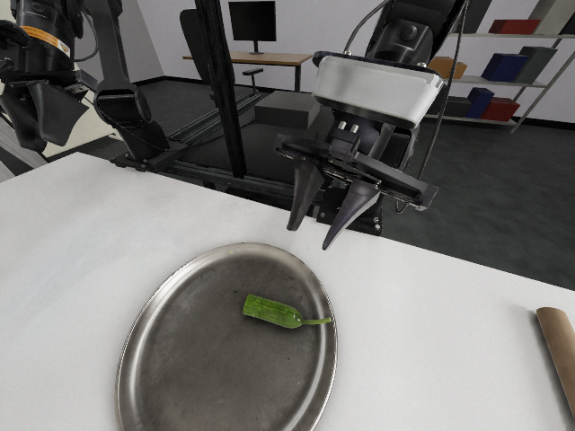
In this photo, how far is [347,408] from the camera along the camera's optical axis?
0.21 metres

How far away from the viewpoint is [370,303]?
0.939 feet

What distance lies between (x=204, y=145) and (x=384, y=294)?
2.266 ft

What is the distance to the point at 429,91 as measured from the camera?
101 millimetres

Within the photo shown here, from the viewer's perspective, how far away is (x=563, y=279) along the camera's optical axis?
43.78 inches

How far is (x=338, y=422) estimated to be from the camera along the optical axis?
0.20 metres

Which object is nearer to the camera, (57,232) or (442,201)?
(57,232)

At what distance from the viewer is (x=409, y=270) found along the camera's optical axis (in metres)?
0.32

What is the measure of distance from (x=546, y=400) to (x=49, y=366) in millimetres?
571

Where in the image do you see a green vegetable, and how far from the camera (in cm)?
[279, 314], 25.0 cm

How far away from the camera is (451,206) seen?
155.4cm

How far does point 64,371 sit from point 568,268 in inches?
85.03

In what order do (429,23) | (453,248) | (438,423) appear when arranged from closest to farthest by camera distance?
(429,23) → (438,423) → (453,248)

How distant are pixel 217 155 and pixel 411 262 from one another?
23.65 inches

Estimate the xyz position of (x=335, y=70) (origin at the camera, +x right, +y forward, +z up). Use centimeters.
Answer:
(3.0, 12.0, 9.0)

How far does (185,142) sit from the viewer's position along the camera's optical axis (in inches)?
25.45

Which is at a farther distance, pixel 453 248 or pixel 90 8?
pixel 453 248

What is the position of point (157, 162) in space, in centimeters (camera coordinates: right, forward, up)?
(-35.4, 52.9, 14.6)
